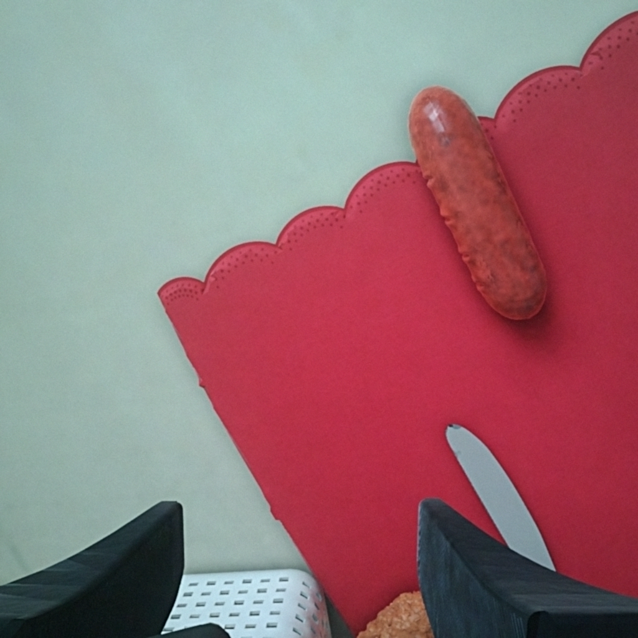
Query: Sideways distance, fingertips to the red sausage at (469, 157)?
[A] 5.8 cm to the right
[B] 5.8 cm to the left
Result: A
Query: vertical distance from gripper axis to the red sausage (end-effector frame)?
[A] 11.2 cm up
[B] 11.2 cm down
Result: A
Query: Lateral offset direction of the silver knife relative to the TCP: left or right?
[A] right
[B] left
Result: A
Query: How far off is the spot at (231, 410) from the hand's fingertips?
[A] 21.6 cm
[B] 89.1 cm
[C] 43.9 cm
[D] 10.6 cm
Result: D
Query: How should I move — left/right, up/down — so the gripper aims at the spot at (445, 187)?
[A] 5.1 cm to the left and 10.3 cm up
[B] 5.1 cm to the right and 10.3 cm up
[C] 5.1 cm to the left and 10.3 cm down
[D] 5.1 cm to the right and 10.3 cm down
Result: B
Query: What's the image-vertical offset of the spot at (370, 86) from the gripper's line in the wrist camera?
[A] 14.8 cm down
[B] 14.8 cm up
Result: B
